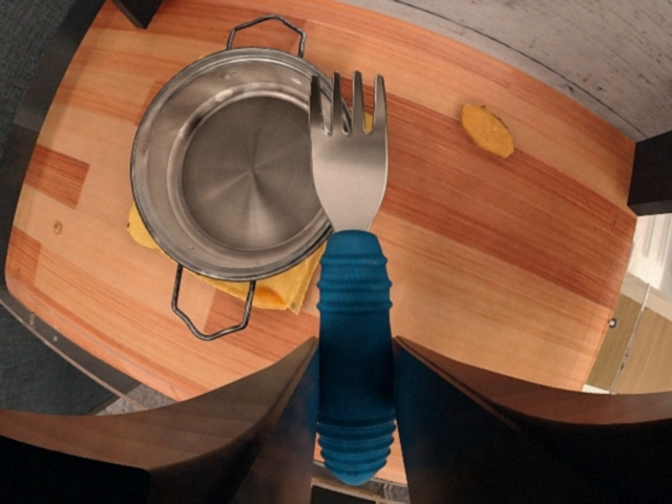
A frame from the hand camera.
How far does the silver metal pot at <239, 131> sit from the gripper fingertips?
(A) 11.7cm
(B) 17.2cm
(A)

